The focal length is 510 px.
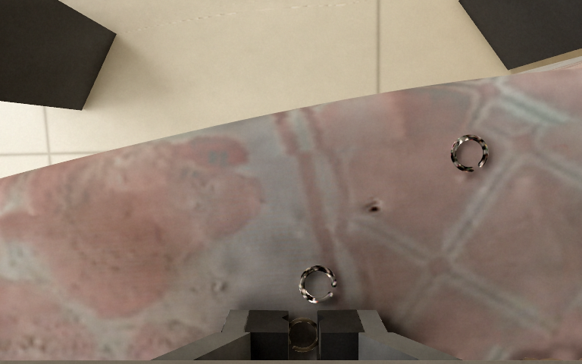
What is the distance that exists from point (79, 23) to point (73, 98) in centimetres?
13.8

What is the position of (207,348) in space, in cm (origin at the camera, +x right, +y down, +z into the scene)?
(-1.6, 3.2, 9.8)

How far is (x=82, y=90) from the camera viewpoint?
81.3cm

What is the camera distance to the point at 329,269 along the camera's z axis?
12.4 centimetres

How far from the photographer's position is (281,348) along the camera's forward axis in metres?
0.109

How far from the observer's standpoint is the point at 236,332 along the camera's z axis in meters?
0.108

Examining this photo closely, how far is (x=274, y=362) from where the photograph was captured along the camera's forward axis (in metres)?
0.075

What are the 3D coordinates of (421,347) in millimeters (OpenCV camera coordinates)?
(25, 32, 99)

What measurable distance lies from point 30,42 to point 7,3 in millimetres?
79

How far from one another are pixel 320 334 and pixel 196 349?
0.028 metres

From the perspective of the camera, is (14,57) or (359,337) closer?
(359,337)

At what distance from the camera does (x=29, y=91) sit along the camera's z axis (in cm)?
66.4

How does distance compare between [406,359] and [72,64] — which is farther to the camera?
[72,64]

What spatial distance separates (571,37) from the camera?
24.71 inches

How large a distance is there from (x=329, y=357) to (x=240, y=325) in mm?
21

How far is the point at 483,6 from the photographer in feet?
2.508

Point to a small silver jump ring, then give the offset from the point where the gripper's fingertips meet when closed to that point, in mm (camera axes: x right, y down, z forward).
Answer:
(456, 163), offset (37, -44, -7)

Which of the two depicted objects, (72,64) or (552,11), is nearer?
(552,11)
